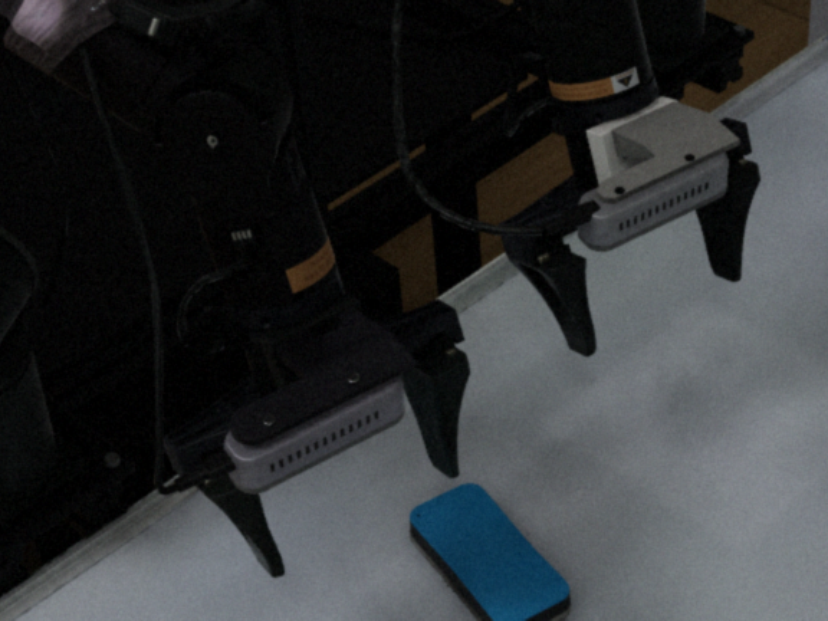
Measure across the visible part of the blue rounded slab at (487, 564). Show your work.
Real span ~ 5.1 cm
Edge pixels: (455, 593), (521, 534)
Span in the image = sqrt((521 - 455)**2 + (593 - 534)**2) = 89 px
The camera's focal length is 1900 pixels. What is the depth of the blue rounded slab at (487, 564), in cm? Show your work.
Depth = focal length * real span / span in the image = 1900 * 5.1 / 89 = 108.9 cm
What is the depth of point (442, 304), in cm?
99.5
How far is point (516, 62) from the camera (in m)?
1.100
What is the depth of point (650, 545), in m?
1.107
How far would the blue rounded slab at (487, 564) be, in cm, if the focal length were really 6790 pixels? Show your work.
Depth = focal length * real span / span in the image = 6790 * 5.1 / 89 = 389.1 cm
